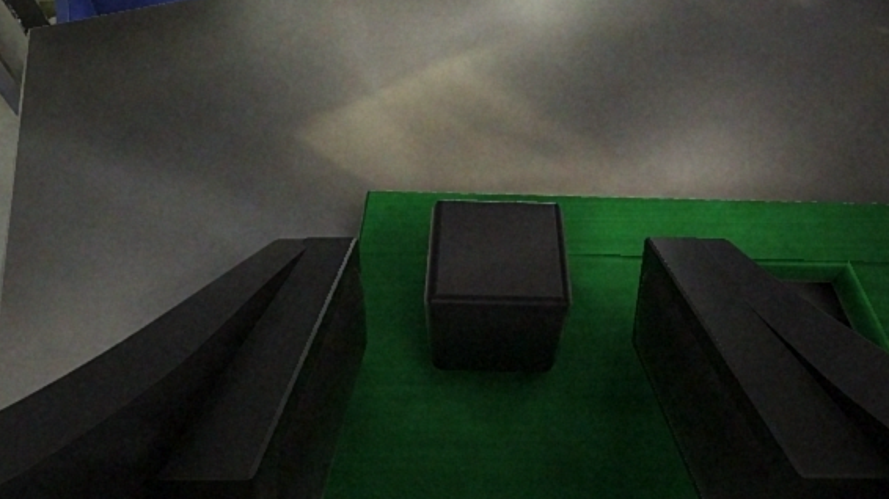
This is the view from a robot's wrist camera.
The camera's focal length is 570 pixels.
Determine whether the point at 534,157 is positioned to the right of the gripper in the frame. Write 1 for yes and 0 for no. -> 1
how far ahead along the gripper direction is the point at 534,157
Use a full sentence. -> In the gripper's forward direction, the gap from the tips to the point at 534,157 measures 60 mm.
